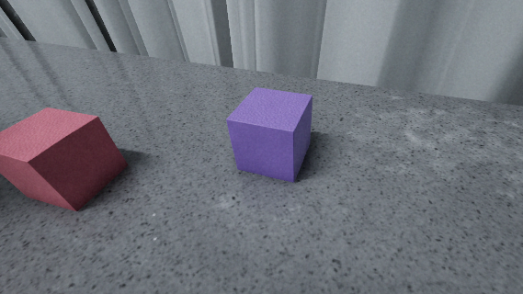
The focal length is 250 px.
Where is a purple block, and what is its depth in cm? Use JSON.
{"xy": [278, 125], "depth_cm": 20.2}
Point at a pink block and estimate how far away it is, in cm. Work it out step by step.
Location: (67, 161)
Opposite edges: (19, 189), (98, 116)
Size in the image = sqrt((98 - 19)^2 + (189 - 116)^2) = 108 px
Physical size ≈ 9.2 cm
Depth = focal length * physical size / size in the image = 250 * 9.2 / 108 = 21.3 cm
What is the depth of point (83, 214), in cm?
21.4
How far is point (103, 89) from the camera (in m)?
0.39
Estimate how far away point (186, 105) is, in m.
0.35
